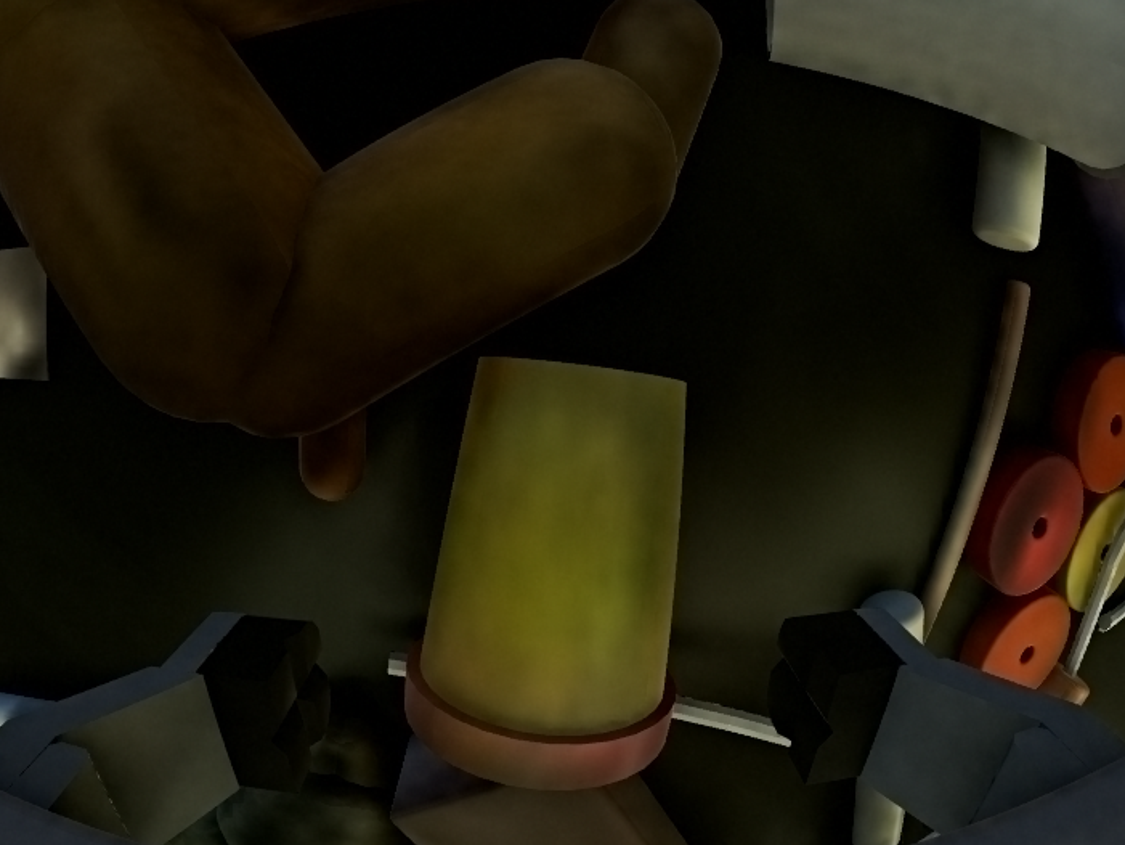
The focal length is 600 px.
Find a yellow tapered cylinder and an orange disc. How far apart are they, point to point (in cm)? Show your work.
Yellow tapered cylinder: at (546, 712), depth ≈ 7.7 cm
Orange disc: at (1098, 429), depth ≈ 9.8 cm
Offset in the image plane ≈ 14.1 cm
Depth offset = 9.8 − 7.7 = 2.1 cm
Total distance = √(offset in the image plane² + depth offset²) = √(14.1² + 2.1²) = 14.3 cm
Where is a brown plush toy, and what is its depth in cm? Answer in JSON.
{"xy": [320, 262], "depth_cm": 6.8}
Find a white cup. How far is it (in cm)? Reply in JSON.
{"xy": [1042, 20], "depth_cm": 4.3}
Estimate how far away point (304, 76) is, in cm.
9.3
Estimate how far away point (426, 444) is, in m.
0.112
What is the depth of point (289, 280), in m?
0.069
